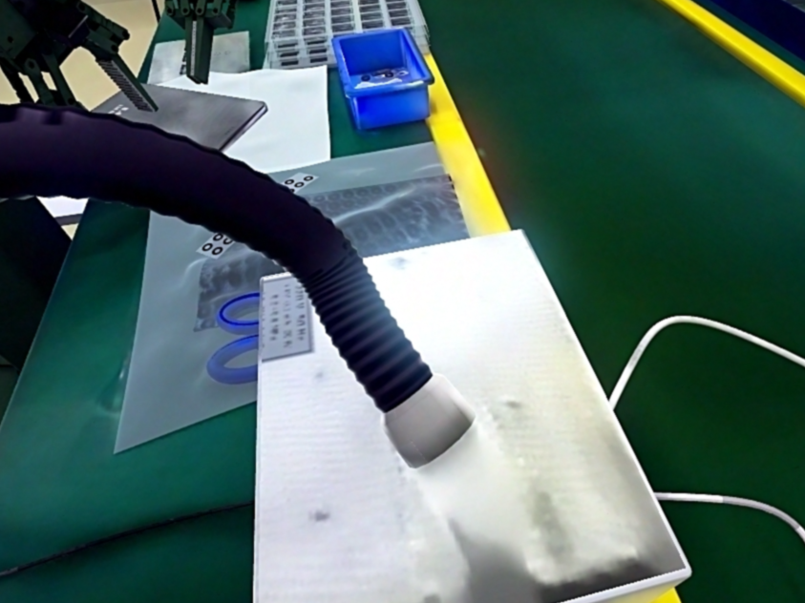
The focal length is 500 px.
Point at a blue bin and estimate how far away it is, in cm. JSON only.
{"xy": [409, 60], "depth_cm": 63.9}
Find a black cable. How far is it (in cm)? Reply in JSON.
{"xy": [60, 554], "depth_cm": 29.0}
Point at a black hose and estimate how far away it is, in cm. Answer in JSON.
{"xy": [159, 178], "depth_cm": 16.9}
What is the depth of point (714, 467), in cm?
31.7
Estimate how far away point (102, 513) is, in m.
0.308
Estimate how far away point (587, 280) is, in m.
0.424
